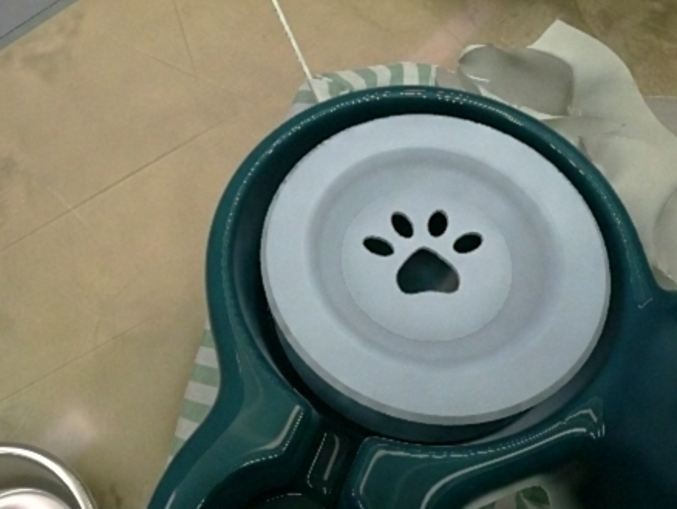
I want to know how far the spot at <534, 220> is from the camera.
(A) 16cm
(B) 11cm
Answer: A
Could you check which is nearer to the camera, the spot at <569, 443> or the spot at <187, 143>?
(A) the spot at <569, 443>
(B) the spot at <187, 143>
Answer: A
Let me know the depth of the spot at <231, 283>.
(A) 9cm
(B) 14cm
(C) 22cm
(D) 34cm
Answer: B
